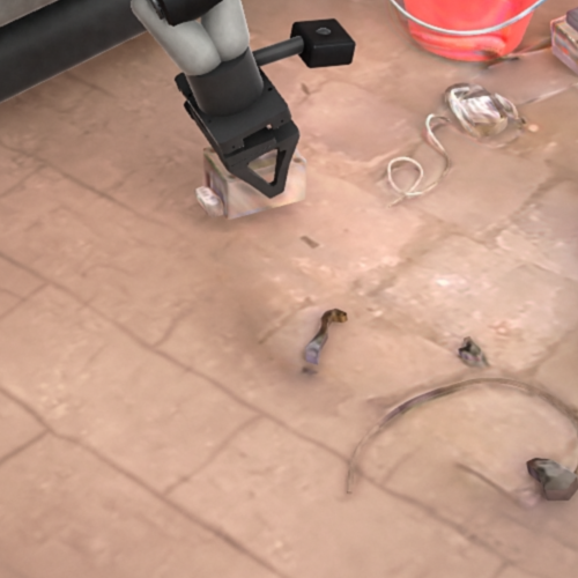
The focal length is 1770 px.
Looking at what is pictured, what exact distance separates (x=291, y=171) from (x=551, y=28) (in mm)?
359

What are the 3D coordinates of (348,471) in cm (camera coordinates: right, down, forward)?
(4.4, 13.6, 132.4)

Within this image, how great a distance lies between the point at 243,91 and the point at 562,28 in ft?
1.361

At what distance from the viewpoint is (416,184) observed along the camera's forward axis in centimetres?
157.8

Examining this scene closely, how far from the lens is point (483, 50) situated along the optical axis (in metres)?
1.713

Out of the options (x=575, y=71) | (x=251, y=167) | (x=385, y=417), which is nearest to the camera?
(x=385, y=417)

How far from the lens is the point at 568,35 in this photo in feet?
5.541

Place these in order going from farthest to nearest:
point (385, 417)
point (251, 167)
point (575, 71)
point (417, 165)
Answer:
1. point (575, 71)
2. point (417, 165)
3. point (251, 167)
4. point (385, 417)

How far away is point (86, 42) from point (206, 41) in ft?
0.866

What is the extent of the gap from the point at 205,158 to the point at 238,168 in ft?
0.267

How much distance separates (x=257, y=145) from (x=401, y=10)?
321 mm

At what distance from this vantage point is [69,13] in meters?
1.611

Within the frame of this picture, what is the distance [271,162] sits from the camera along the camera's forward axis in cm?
149.9

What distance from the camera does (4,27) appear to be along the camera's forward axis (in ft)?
5.197

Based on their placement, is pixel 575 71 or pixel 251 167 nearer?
pixel 251 167

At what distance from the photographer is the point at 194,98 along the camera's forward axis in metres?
1.462

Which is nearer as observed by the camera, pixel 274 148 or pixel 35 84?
pixel 274 148

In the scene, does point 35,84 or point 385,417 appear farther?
point 35,84

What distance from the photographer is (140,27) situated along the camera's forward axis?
167.2 centimetres

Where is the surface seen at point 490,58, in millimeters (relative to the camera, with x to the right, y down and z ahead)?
(196, -225, 1725)

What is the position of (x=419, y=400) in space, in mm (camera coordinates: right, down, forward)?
(101, 87, 1379)

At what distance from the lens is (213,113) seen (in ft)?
4.723

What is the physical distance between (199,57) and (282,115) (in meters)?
0.084
